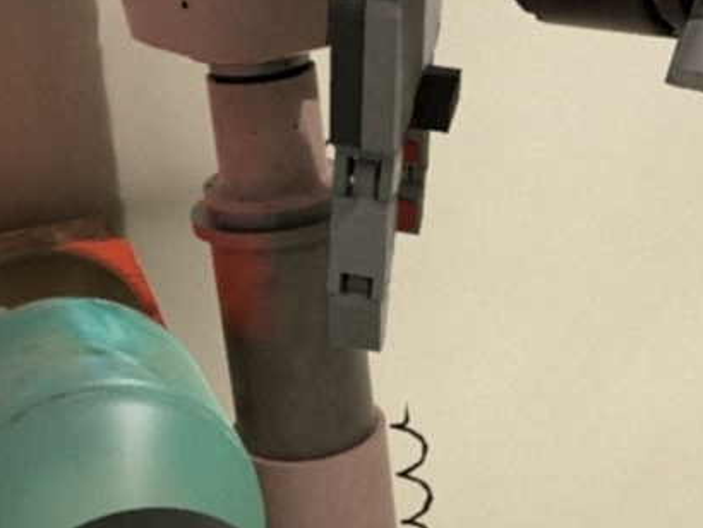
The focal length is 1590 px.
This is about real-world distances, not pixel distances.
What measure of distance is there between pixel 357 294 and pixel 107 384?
0.23m

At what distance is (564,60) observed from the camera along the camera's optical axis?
1981 millimetres

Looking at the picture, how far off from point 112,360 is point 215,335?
1115 millimetres

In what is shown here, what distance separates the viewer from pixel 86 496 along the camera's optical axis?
803mm

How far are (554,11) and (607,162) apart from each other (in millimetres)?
1104

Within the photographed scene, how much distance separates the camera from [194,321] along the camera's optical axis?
196.7cm

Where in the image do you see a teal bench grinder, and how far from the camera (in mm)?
(81, 432), 818 mm

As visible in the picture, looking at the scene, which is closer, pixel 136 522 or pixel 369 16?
pixel 136 522

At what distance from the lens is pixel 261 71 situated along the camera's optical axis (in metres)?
1.39

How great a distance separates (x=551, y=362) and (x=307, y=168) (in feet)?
2.55

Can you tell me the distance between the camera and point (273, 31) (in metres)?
1.30

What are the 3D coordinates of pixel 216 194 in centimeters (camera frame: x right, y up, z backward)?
(-12.3, 6.3, -144.9)

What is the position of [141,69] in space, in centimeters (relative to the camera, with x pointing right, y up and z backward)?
(-24.4, 22.6, -184.8)

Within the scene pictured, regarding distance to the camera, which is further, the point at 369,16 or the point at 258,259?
the point at 258,259

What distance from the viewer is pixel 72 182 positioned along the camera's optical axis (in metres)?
1.87

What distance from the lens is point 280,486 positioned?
150.9 cm

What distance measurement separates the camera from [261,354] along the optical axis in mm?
1472
